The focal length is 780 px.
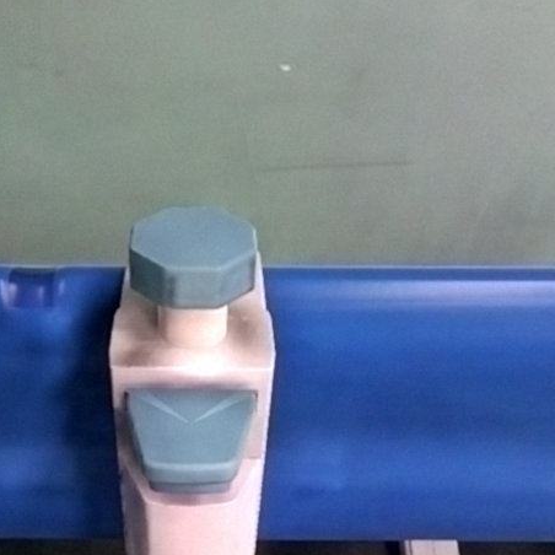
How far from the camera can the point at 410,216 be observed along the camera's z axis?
69.9cm

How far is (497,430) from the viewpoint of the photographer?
0.158m

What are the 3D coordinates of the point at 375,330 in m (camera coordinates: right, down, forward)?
(0.017, 0.010, 0.140)

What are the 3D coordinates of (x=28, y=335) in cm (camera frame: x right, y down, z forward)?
(-4.4, 1.0, 13.5)

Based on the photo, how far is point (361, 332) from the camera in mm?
140

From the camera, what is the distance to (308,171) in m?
0.645

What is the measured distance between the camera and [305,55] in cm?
56.6

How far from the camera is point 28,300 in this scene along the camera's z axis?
13.5 centimetres

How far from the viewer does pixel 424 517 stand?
171 millimetres

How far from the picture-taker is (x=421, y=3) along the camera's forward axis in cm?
54.8

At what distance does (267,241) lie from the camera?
0.701 meters

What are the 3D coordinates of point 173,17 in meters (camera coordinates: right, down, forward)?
(-0.070, -0.166, 0.530)
